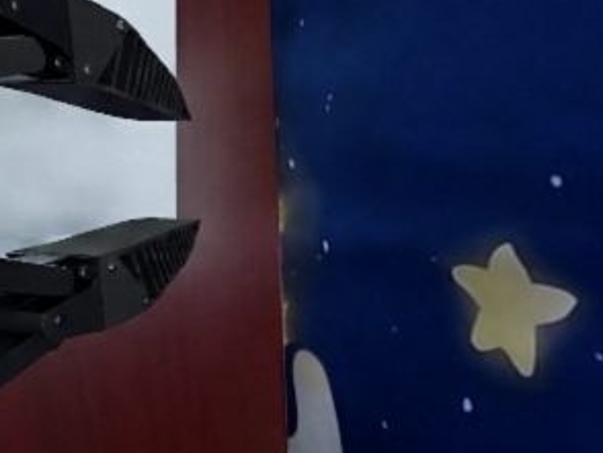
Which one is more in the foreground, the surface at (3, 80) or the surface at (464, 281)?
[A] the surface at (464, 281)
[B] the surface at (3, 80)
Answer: [B] the surface at (3, 80)
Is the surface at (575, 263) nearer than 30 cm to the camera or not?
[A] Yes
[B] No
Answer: [A] Yes
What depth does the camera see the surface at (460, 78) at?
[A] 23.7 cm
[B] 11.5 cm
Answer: [A] 23.7 cm
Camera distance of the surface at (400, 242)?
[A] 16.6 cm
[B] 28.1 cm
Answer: [B] 28.1 cm
